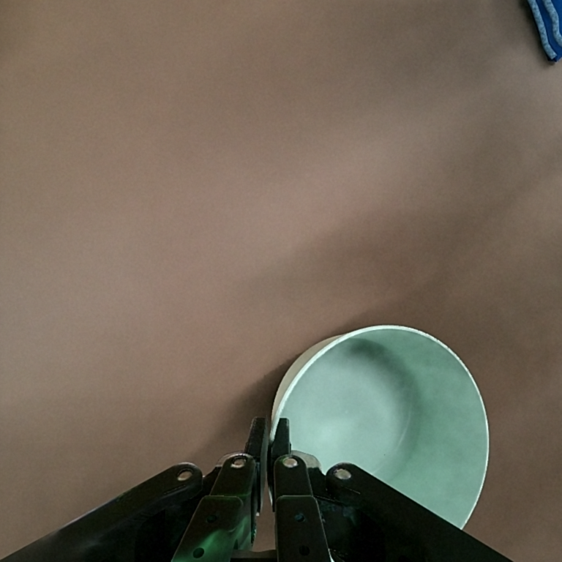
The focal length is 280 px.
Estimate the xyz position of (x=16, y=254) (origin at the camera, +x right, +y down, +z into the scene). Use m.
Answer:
(-0.148, -0.015, 0.154)

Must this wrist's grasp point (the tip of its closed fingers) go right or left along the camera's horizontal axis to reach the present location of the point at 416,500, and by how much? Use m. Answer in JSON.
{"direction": "right", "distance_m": 0.081}

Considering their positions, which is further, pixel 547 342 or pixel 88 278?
pixel 547 342

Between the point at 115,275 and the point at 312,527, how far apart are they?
0.515 feet

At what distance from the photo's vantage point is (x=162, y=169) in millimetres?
173

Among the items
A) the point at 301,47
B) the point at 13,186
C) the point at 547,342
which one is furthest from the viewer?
the point at 547,342

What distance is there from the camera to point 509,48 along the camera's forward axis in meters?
0.240

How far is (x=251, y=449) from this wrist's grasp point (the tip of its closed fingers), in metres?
0.035

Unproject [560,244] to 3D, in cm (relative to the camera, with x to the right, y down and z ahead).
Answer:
(24.7, -3.3, 24.4)

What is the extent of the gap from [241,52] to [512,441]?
358mm

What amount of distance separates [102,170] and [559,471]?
1.362 feet

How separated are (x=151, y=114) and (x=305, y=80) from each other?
0.109 meters

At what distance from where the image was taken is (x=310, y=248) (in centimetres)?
19.2

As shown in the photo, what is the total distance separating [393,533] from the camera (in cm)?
7.6

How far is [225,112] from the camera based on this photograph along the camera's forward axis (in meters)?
0.183

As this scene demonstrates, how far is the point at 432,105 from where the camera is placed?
0.220 metres

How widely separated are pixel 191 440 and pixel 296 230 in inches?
5.92

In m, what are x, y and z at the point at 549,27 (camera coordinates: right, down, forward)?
(0.233, -0.219, 0.239)

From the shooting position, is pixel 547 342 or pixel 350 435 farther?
pixel 547 342

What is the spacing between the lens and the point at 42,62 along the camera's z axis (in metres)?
0.161

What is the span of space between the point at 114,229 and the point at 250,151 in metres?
0.099

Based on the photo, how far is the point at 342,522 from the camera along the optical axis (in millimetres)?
89

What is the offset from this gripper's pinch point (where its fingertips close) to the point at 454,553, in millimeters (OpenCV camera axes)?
(45, -18, -79)

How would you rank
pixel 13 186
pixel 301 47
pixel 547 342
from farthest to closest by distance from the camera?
pixel 547 342, pixel 301 47, pixel 13 186

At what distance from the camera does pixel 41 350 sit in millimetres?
155

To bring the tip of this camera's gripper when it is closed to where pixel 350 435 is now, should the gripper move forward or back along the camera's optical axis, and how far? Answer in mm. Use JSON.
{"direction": "forward", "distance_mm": 33}

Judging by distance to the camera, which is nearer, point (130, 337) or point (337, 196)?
point (130, 337)
